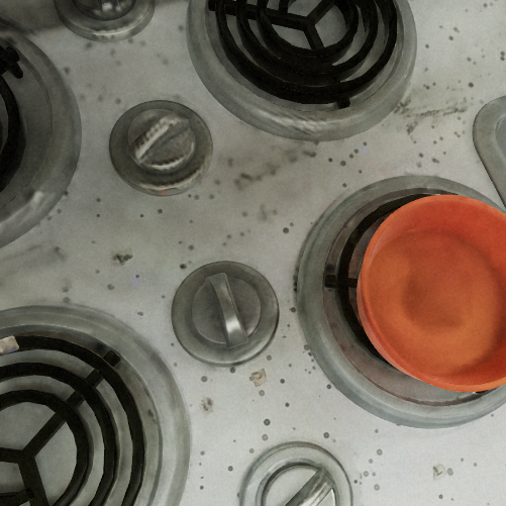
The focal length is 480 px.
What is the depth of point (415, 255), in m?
0.241
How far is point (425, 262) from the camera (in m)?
0.241
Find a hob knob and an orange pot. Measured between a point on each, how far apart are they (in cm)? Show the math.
Hob knob: at (217, 313), depth ≈ 22.9 cm
Orange pot: at (459, 279), depth ≈ 24.2 cm
Offset across the image ≈ 12.0 cm
Depth offset = 24.2 − 22.9 = 1.3 cm
Straight-line distance = √(offset across the image² + depth offset²) = √(12.0² + 1.3²) = 12.1 cm
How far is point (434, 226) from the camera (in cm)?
24.2
